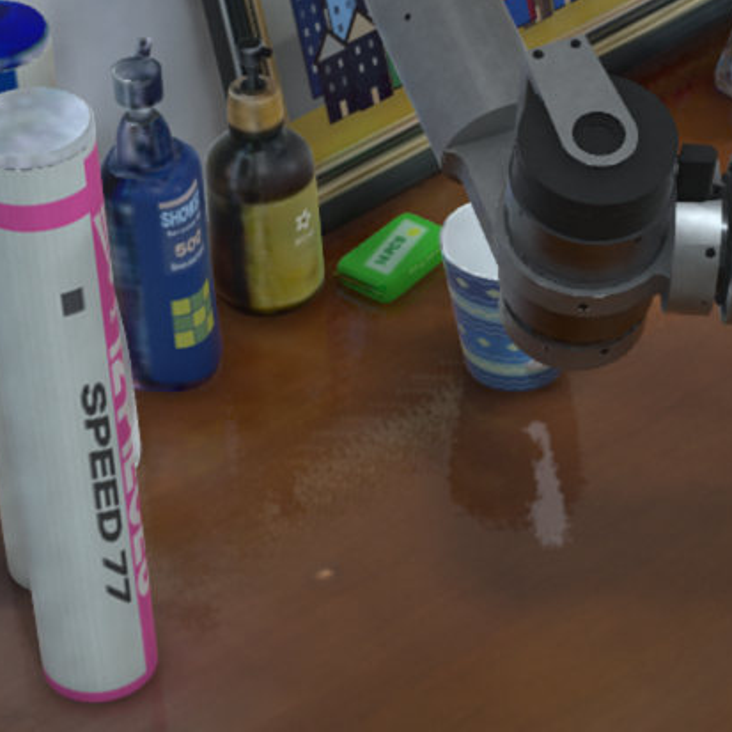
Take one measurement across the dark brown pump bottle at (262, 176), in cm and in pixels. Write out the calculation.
True span ~ 7.4 cm
Endpoints: (205, 182), (315, 172)
Apparent span = sqrt((315 - 205)**2 + (182 - 172)**2) = 110 px
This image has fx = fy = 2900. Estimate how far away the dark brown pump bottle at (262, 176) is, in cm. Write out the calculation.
Distance from the camera = focal length * true span / apparent span = 2900 * 7.4 / 110 = 195.1 cm
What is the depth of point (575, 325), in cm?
137.7
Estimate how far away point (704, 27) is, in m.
2.246
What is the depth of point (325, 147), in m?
2.055
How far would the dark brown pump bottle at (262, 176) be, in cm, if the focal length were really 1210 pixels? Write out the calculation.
Distance from the camera = focal length * true span / apparent span = 1210 * 7.4 / 110 = 81.4 cm
